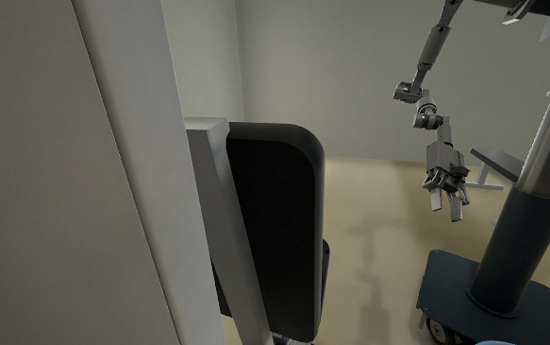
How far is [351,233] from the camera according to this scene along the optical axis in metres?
1.871

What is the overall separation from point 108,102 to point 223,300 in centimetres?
49.4

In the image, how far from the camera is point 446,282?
1.081 meters

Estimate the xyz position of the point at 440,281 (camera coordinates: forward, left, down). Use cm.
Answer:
(108.8, -84.6, 55.7)

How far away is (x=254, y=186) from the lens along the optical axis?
27.9 centimetres

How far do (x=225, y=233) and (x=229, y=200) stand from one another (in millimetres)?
58

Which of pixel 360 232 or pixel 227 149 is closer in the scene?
pixel 227 149

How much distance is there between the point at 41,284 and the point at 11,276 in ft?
0.040

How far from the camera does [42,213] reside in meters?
0.102

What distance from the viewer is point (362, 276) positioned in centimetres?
144.6

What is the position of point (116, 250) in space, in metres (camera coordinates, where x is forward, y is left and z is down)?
(0.134, 0.093, 0.046)

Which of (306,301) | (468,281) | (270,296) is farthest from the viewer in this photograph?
(468,281)

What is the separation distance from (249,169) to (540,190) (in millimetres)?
1068

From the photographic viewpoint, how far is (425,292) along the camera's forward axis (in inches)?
40.66

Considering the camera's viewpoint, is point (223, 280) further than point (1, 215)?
Yes

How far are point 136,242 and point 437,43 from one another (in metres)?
1.040

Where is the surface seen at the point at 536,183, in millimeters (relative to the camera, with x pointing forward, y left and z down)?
(742, -919, 42)

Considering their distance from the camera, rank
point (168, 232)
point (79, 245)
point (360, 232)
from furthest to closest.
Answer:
1. point (360, 232)
2. point (168, 232)
3. point (79, 245)

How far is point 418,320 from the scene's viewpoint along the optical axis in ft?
3.780

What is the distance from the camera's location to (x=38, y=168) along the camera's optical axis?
9.9cm

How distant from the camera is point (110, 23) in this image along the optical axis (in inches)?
4.61

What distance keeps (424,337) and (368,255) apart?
0.590 m
